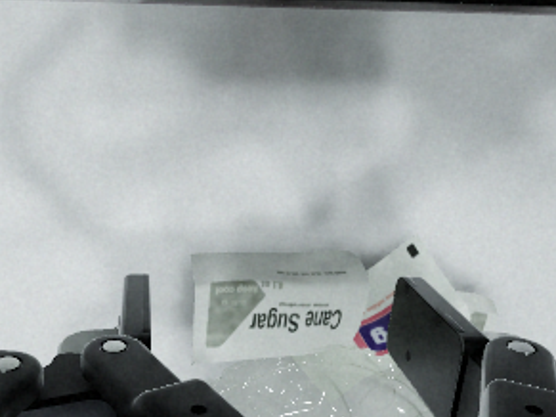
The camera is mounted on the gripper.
Question: If I'm looking through this camera, how far away is the paper sugar sachet at (230, 297) (inches)? Tell me briefly.
Answer: Maybe 7.4 in.

Question: I'm trying to tell which is farther from the camera, point (21, 184) or point (539, 276). Answer in a sentence.
Answer: It's point (539, 276).

Question: What's the distance from my viewpoint to point (543, 20) (inches)? Answer in a sentence.
Answer: It's 8.1 in away.

Question: Quick one: depth of point (23, 316) (inches)? Tell me briefly.
Answer: 7.2 in.

Question: Point (209, 396) nearer to the lens than point (193, 175)? Reply YES or NO.
Answer: YES

Question: If I'm looking through this camera, how far away is point (218, 280) (inches)? Answer in a sentence.
Answer: It's roughly 7.4 in from the lens.

Question: If you measured straight from the paper sugar sachet at (230, 297) to point (543, 20) with a ruler, what would you get (inches)? Answer in a sentence.
Answer: My estimate is 4.9 in.

